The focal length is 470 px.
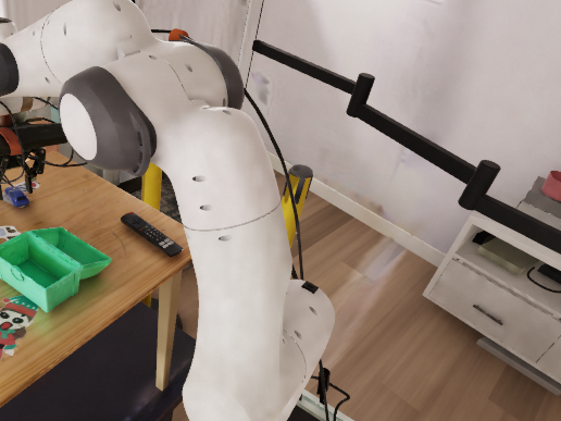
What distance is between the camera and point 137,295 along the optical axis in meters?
0.824

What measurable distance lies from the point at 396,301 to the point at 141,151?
222.6cm

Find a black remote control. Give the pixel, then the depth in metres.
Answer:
(127, 218), 0.970 metres

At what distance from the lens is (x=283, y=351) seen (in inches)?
20.23

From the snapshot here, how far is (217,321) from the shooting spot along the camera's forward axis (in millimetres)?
495

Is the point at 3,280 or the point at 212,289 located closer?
the point at 212,289

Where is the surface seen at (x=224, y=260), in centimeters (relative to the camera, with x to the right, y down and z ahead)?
(-5.9, 5.2, 47.7)

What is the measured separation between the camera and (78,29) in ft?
1.634

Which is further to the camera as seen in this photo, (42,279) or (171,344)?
(171,344)

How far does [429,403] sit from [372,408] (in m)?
0.270

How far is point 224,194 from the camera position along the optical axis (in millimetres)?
455

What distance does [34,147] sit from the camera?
32.69 inches

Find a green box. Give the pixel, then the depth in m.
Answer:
(25, 263), 0.811 m

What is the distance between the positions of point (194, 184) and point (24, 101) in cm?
46.5

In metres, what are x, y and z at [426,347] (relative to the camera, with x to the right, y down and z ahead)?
(0.670, 0.649, 2.280)

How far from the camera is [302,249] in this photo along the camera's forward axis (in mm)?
2663

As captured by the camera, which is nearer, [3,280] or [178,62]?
[178,62]

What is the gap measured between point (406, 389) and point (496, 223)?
2.722 ft

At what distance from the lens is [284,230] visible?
51.1 centimetres
